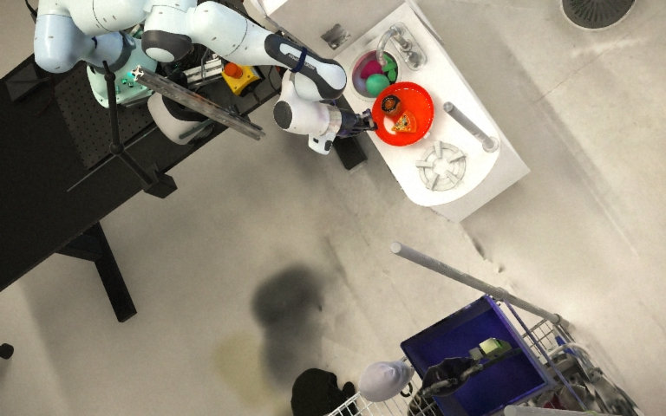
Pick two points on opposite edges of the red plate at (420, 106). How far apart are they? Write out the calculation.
Physical span ≈ 18.1 cm
Opposite edges: (398, 82), (408, 145)
Apparent span = √((408 − 398)² + (145 − 82)²) = 64 px
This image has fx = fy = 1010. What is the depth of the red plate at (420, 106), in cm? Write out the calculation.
Distance = focal length × physical span / apparent span = 1010 × 18.1 / 64 = 285.6 cm
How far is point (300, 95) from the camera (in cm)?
256.8
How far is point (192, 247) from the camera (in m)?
3.555
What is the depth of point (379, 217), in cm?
327.9
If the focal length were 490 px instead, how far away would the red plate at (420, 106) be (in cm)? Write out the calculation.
Distance = focal length × physical span / apparent span = 490 × 18.1 / 64 = 138.6 cm
